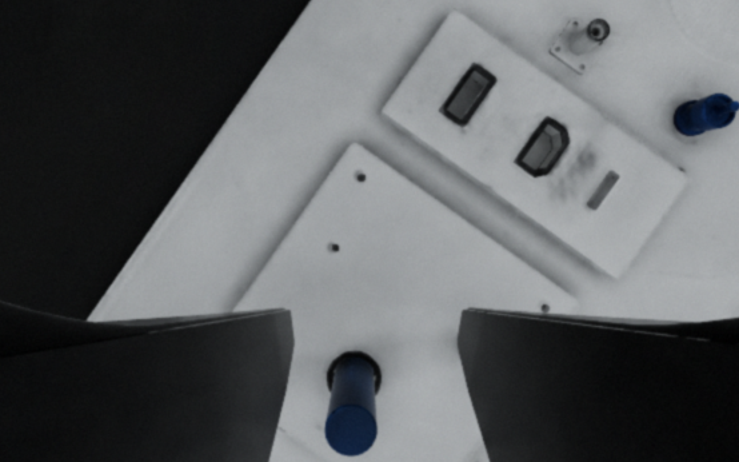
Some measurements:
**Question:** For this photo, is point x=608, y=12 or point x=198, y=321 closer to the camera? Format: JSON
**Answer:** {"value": "point x=198, y=321"}

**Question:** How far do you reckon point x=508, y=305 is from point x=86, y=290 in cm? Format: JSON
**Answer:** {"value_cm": 17.9}

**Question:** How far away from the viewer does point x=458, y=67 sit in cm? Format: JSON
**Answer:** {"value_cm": 16.6}

